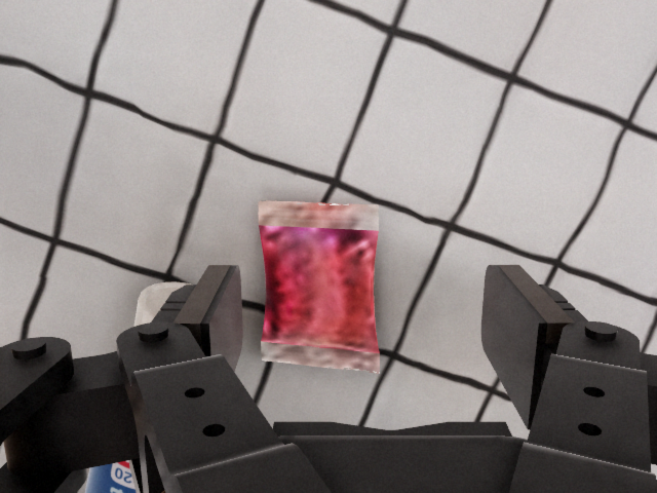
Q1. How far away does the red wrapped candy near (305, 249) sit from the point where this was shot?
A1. About 18.4 cm from the camera.

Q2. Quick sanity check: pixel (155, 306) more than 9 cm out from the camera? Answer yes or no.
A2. yes

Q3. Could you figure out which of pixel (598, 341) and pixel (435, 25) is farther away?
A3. That would be pixel (435, 25).

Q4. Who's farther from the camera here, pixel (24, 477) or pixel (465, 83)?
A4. That's pixel (465, 83).

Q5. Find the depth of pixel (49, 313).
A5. Somewhere near 19.8 cm.

